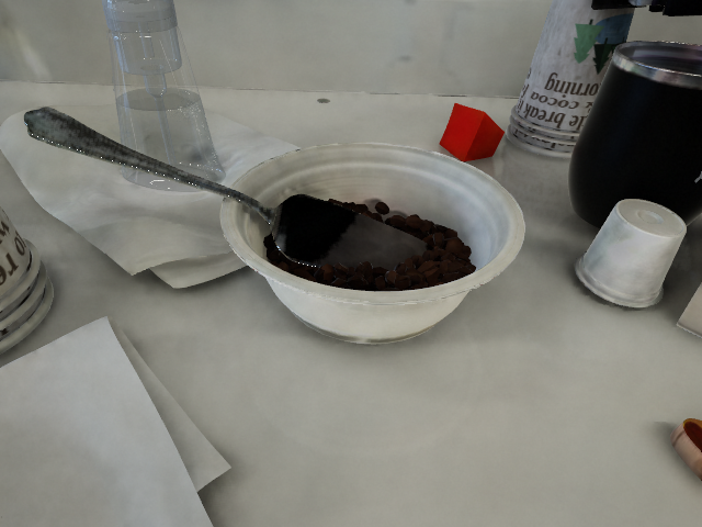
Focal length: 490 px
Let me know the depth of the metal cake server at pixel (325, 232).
Around 273 mm
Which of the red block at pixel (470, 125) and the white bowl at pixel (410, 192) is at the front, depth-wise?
The white bowl
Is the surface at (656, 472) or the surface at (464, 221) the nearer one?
The surface at (656, 472)
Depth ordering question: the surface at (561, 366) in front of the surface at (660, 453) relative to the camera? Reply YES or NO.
NO
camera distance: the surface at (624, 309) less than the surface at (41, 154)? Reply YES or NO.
YES
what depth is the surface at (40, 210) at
Around 347 mm
